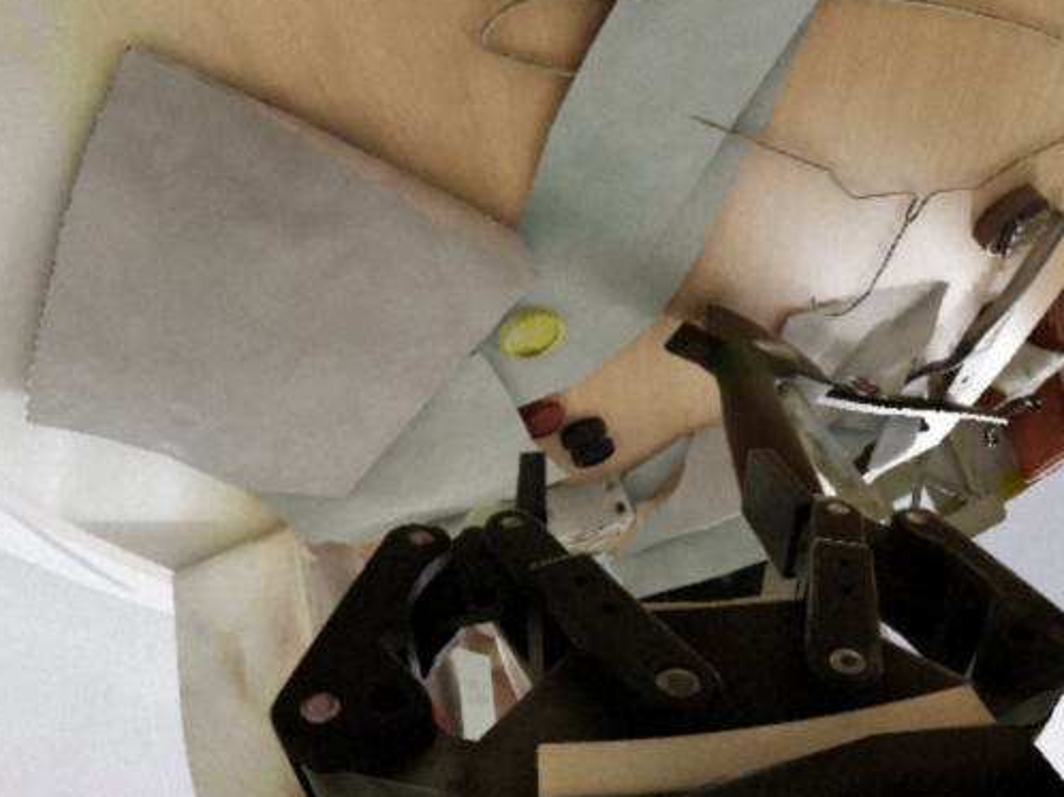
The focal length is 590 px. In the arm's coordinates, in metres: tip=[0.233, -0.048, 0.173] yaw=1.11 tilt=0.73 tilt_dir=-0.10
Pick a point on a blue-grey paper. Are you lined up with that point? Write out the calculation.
Blue-grey paper: at (637, 88)
Going straight down, the gripper lands at: (530, 227)
Error right in the image ≈ 0.038 m
Error up in the image ≈ 0.060 m
Image right, in the arm's axes = (cos(yaw), sin(yaw)) = (cos(1.11), sin(1.11)) = (0.445, 0.896)
Image up, in the arm's axes = (-sin(yaw), cos(yaw)) = (-0.896, 0.445)
Move = error right · image right + error up · image up = 0.038 · (0.445, 0.896) + 0.060 · (-0.896, 0.445) = (-0.037, 0.061) m
Target = tip + move = (0.233, -0.048) + (-0.037, 0.061) = (0.196, 0.013) m
Length of the move = √((-0.037)² + 0.061²) = 0.071 m
Lined up (within 0.02 m)? 0.071 ≥ 0.02, so no
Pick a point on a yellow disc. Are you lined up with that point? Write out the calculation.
Yellow disc: at (522, 330)
Going straight down, the gripper lands at: (530, 227)
Error right in the image ≈ -0.006 m
Error up in the image ≈ -0.058 m
Image right, in the arm's axes = (cos(yaw), sin(yaw)) = (cos(1.11), sin(1.11)) = (0.445, 0.896)
Image up, in the arm's axes = (-sin(yaw), cos(yaw)) = (-0.896, 0.445)
Move = error right · image right + error up · image up = -0.006 · (0.445, 0.896) + (-0.058) · (-0.896, 0.445) = (0.049, -0.031) m
Target = tip + move = (0.233, -0.048) + (0.049, -0.031) = (0.282, -0.079) m
Length of the move = √(0.049² + (-0.031)²) = 0.058 m
Lined up (within 0.02 m)? 0.058 ≥ 0.02, so no
